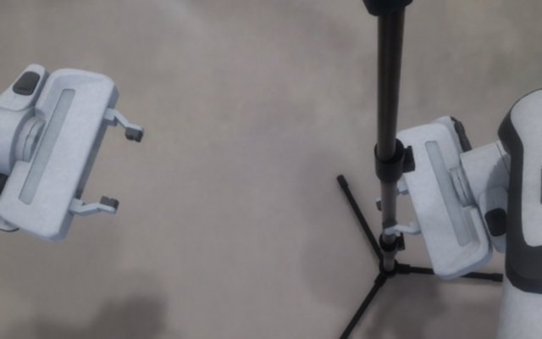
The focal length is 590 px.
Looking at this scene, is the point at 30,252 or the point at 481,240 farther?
the point at 30,252

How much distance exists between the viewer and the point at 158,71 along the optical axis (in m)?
1.412

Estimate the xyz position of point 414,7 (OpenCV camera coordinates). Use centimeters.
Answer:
(32.6, -36.8, 134.4)

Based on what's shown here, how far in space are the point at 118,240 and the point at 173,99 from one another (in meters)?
0.346

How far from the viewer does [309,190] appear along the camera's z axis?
1.238 m

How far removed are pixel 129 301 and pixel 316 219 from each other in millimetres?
423

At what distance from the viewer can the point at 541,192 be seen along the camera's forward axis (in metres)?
0.512

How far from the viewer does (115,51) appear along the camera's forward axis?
145.7cm

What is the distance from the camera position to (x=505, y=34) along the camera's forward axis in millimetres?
1279

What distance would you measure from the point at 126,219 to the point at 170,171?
14.0cm

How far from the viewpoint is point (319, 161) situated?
125.6cm

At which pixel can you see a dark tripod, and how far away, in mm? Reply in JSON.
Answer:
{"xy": [385, 151], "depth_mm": 550}

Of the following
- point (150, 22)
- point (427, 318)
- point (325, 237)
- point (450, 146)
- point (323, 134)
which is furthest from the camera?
point (150, 22)

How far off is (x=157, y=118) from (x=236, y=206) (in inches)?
11.58

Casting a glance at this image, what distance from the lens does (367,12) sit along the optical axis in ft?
4.470

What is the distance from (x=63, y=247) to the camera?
1297 millimetres

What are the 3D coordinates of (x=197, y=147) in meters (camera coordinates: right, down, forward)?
(-0.163, -0.048, 1.321)

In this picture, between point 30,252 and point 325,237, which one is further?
point 30,252
